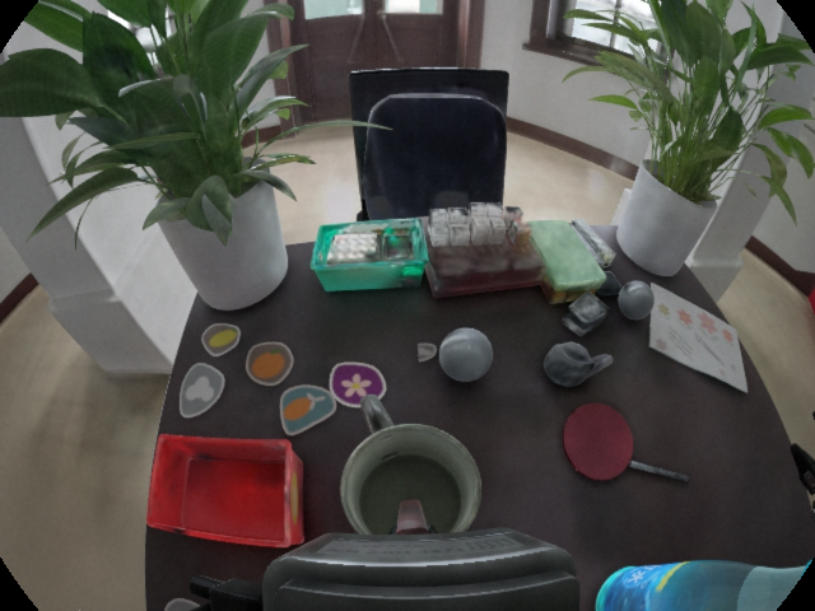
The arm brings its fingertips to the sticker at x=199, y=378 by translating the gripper 25.8 centimetres to the left, 5.3 centimetres up and 18.2 centimetres forward.
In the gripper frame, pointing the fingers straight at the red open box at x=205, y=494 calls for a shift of 20.7 centimetres to the left and 5.7 centimetres down.
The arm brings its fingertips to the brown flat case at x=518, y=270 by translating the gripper 14.3 centimetres to the right, 19.5 centimetres up and 24.1 centimetres forward.
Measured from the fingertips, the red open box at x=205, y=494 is 23.7 centimetres away.
